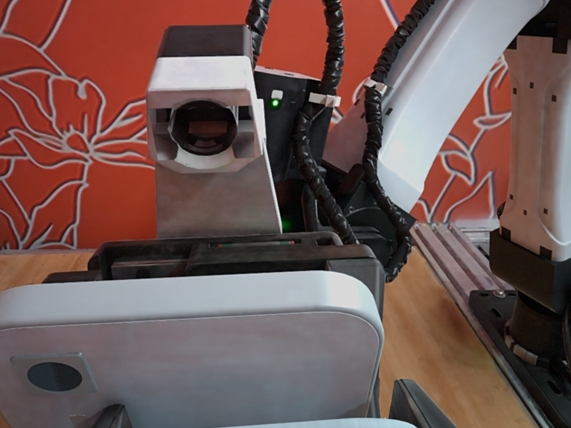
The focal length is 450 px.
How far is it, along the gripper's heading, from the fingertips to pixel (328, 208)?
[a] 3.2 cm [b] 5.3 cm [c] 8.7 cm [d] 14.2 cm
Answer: d
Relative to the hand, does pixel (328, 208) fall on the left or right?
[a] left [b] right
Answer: b
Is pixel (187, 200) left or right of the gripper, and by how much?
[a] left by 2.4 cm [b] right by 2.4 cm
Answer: a
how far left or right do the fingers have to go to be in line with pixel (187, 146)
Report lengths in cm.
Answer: Left by 1.9 cm
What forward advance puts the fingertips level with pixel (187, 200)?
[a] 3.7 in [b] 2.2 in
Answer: a
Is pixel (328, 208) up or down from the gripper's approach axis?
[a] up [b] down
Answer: b
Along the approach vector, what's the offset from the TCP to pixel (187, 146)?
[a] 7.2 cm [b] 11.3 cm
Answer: a
